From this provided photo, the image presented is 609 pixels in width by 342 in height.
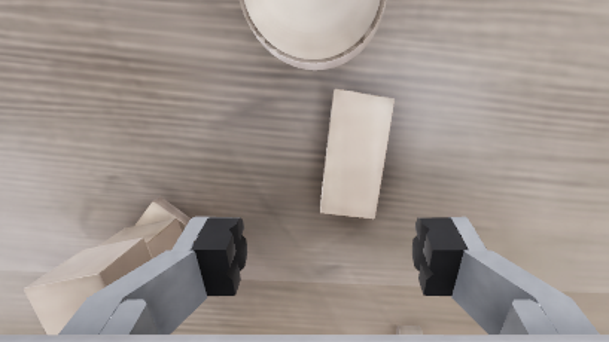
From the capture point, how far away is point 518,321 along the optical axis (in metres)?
0.063

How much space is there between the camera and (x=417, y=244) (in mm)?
100

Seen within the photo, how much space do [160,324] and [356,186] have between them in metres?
0.104

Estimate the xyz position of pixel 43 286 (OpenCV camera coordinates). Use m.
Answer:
(-0.094, 0.042, 0.128)

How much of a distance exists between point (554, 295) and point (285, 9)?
9.5 centimetres

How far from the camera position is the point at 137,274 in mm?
81

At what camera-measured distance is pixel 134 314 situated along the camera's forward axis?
0.230 feet

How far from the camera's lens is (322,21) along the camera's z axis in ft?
0.295

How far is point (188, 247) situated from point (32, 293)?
3.29 inches

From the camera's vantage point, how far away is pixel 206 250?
0.089 meters

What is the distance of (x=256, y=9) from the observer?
0.095 m

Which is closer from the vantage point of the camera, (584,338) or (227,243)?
(584,338)

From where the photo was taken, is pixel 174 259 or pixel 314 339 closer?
pixel 314 339

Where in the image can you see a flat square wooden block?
(158, 214)

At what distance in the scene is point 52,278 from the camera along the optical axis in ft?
0.430

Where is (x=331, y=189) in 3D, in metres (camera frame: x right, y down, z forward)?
(0.015, 0.009, 0.164)

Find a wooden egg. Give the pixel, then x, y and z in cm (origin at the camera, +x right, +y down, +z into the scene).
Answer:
[300, 9], at (0.0, -4.2, 8.8)

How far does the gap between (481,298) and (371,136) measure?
9.1cm

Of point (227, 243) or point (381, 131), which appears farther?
point (381, 131)
